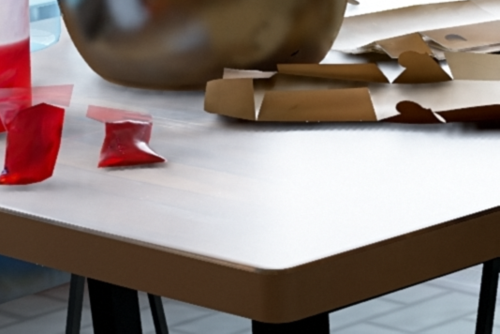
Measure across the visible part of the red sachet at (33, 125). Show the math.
Actual span ≈ 6.3 cm
Endpoints: (32, 183), (35, 86)
Span in the image = √((35 − 32)² + (183 − 86)²) = 97 px
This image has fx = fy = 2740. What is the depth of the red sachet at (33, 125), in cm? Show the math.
Distance = focal length × actual span ÷ span in the image = 2740 × 6.3 ÷ 97 = 178.0 cm
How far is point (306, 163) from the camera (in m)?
1.756
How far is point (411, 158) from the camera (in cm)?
175.2
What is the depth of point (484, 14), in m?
2.204
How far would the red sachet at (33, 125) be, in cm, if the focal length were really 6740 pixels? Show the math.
Distance = focal length × actual span ÷ span in the image = 6740 × 6.3 ÷ 97 = 437.8 cm
